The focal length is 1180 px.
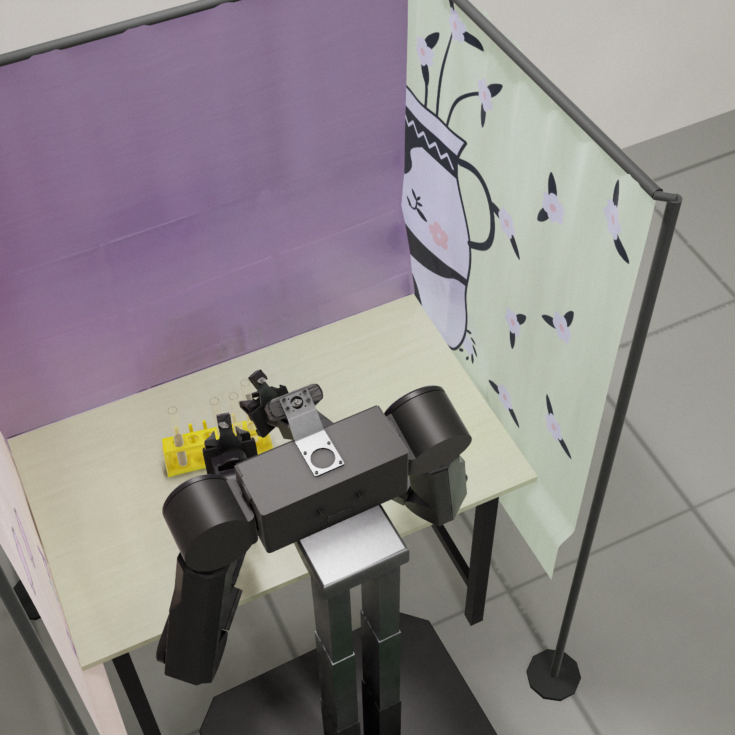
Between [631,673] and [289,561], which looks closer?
[289,561]

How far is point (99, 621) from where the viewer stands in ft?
7.80

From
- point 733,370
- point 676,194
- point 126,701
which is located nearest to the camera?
point 676,194

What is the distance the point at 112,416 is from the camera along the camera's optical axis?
8.848 ft

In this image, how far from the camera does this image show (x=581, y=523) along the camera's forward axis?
334.5cm

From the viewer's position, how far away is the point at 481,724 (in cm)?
272.0

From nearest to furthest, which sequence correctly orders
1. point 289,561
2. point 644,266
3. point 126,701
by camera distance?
point 289,561 → point 126,701 → point 644,266

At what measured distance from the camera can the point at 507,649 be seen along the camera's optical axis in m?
3.11

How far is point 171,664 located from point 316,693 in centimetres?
75.1

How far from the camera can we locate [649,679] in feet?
10.01

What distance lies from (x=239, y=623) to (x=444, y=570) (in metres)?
0.58

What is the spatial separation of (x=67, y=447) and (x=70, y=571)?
0.32 m

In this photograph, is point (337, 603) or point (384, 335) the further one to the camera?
point (384, 335)

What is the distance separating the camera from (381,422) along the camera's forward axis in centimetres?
193.3

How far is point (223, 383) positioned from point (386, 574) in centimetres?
92.0

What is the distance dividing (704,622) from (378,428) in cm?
161.6

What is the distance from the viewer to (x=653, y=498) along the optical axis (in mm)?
3392

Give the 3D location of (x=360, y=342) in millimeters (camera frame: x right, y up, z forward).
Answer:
(-17, 60, 2823)

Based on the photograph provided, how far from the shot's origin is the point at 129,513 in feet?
8.32

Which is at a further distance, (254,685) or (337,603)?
(254,685)

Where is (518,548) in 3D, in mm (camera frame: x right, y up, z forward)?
(421, -505, 3298)

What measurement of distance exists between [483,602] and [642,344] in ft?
4.16

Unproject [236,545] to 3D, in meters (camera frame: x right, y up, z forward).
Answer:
(-0.209, -0.283, 1.877)
